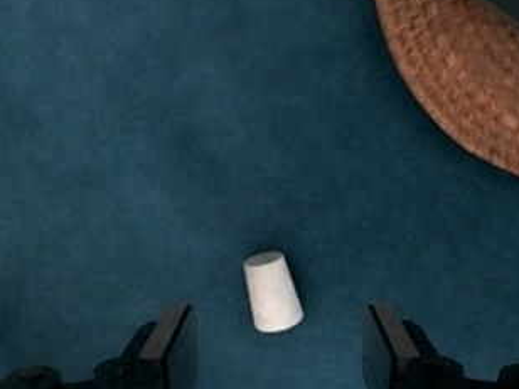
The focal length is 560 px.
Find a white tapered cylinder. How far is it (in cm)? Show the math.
Location: (272, 270)
Edge pixels: (257, 254), (282, 329)
Span in pixels = sqrt((282 - 257)**2 + (329 - 254)**2) = 79 px
Physical span ~ 3.1 cm
Depth = focal length * physical span / span in pixels = 560 * 3.1 / 79 = 22.0 cm
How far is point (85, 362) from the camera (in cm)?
24.8
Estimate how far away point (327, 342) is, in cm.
24.3
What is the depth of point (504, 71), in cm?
19.0
